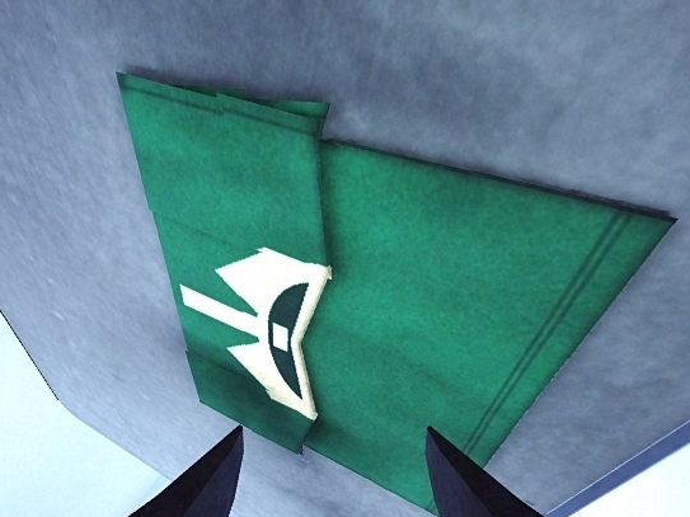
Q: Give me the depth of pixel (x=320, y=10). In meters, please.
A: 0.155 meters
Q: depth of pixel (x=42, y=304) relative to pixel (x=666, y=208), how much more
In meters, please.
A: 0.334 meters
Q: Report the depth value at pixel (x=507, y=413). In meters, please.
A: 0.228 meters
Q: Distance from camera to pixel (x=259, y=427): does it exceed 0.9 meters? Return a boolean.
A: false
